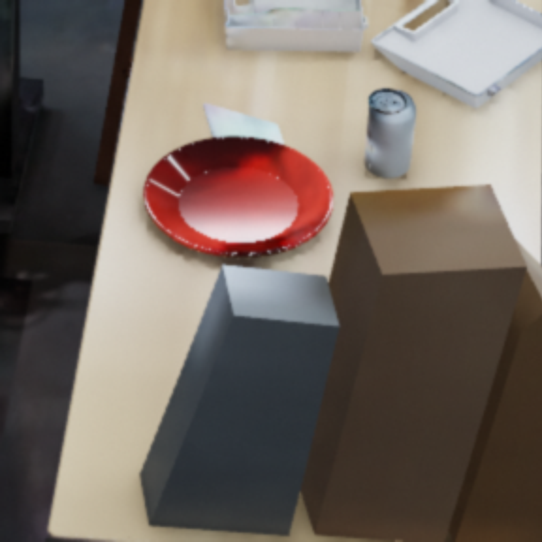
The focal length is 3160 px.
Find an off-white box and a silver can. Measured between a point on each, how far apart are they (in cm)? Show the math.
Off-white box: at (275, 36), depth ≈ 458.3 cm
Silver can: at (390, 149), depth ≈ 435.3 cm
Gap across the image ≈ 24.4 cm
Depth gap = 458.3 − 435.3 = 23.0 cm
Total distance = √(gap across the image² + depth gap²) = √(24.4² + 23.0²) = 33.5 cm
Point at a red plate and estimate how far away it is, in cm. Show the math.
Pixel: (273, 213)
Edges: (143, 196), (333, 196)
Span in pixels = 333 − 143 = 190 px
Physical span ≈ 25.9 cm
Depth = focal length × physical span ÷ span in pixels = 3160 × 25.9 ÷ 190 = 430.8 cm
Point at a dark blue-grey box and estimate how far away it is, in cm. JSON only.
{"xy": [258, 360], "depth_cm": 366.6}
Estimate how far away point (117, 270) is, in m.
4.200
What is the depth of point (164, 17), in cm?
464.1
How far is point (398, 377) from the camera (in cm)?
368.5
